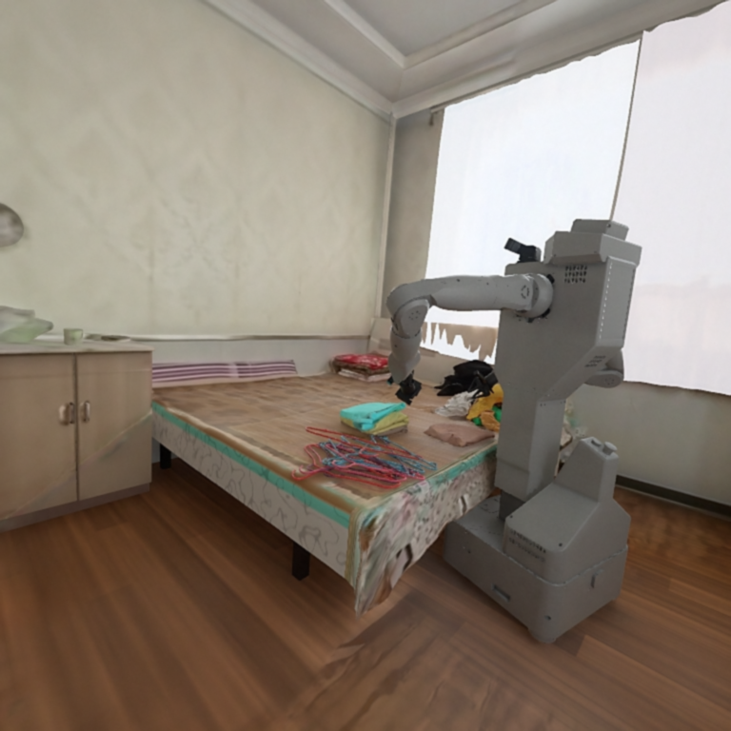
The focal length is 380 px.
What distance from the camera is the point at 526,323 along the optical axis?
1.406 m

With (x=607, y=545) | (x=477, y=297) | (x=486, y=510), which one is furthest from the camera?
(x=486, y=510)

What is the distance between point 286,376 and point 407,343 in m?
1.929

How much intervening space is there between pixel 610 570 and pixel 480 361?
5.548 feet

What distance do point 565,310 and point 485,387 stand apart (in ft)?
2.144

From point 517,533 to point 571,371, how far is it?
1.876 feet

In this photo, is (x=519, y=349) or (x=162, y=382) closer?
(x=519, y=349)

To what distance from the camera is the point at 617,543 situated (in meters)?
1.366

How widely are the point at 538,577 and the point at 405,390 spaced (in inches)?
30.23

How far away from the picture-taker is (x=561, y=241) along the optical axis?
4.084ft

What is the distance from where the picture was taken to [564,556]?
3.863 ft

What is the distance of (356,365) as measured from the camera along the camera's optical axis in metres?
3.166

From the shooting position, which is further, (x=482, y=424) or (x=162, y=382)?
(x=162, y=382)

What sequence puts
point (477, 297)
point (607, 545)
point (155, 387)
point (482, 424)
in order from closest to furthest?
1. point (477, 297)
2. point (607, 545)
3. point (482, 424)
4. point (155, 387)

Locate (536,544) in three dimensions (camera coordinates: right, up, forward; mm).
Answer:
(546, -573, 1223)

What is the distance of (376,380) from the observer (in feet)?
10.355

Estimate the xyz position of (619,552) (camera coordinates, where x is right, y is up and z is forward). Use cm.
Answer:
(91.2, -67.3, 137.7)

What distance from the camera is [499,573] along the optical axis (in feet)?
4.392

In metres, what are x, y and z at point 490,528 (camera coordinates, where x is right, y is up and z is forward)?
(0.483, -0.631, 1.479)

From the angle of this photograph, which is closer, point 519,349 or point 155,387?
point 519,349

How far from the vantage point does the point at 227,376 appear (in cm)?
263.5

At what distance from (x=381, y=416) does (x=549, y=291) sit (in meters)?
0.836

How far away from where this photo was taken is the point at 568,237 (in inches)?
48.22
